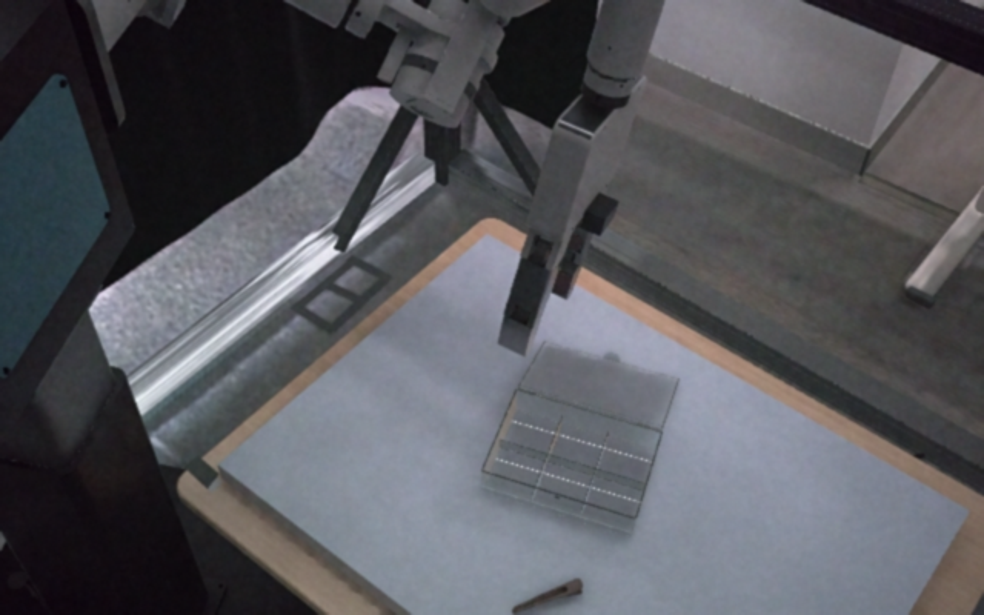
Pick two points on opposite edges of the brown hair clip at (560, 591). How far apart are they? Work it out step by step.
Actual span ≈ 6.7 cm
Opposite edges: (521, 603), (582, 585)
Apparent span = √((582 - 521)² + (603 - 585)²) = 64 px
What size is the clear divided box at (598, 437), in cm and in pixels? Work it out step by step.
Actual span ≈ 18.3 cm
Opposite edges: (507, 409), (656, 456)
Apparent span = √((656 - 507)² + (456 - 409)²) = 156 px
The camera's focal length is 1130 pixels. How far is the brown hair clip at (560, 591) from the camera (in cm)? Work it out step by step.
Depth = focal length · actual span / apparent span = 1130 · 6.7 / 64 = 118.3 cm
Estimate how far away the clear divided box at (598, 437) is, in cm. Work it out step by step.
Depth = focal length · actual span / apparent span = 1130 · 18.3 / 156 = 132.6 cm
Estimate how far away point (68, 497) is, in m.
1.172
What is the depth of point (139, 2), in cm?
113.8
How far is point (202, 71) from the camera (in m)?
2.258
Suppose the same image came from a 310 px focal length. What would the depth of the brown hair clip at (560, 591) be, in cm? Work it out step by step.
Depth = focal length · actual span / apparent span = 310 · 6.7 / 64 = 32.5 cm
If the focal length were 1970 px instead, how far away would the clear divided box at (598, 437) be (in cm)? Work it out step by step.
Depth = focal length · actual span / apparent span = 1970 · 18.3 / 156 = 231.1 cm
